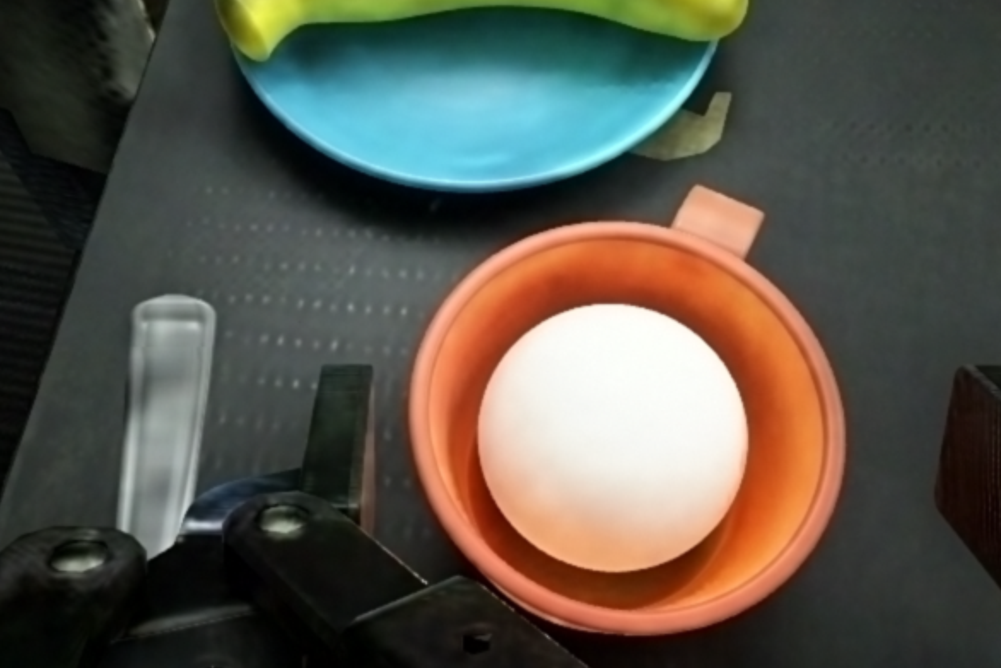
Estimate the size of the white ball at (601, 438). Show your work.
Physical span ≈ 3.8 cm
Endpoints: (478, 438), (747, 438)
Span in the image = 747 - 478 = 269 px
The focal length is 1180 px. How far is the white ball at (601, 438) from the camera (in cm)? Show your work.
Depth = focal length * physical span / span in the image = 1180 * 3.8 / 269 = 16.7 cm
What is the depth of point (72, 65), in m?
0.701
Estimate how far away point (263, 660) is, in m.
0.112
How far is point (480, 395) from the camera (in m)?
0.190
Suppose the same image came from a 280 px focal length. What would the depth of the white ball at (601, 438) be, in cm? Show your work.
Depth = focal length * physical span / span in the image = 280 * 3.8 / 269 = 4.0 cm
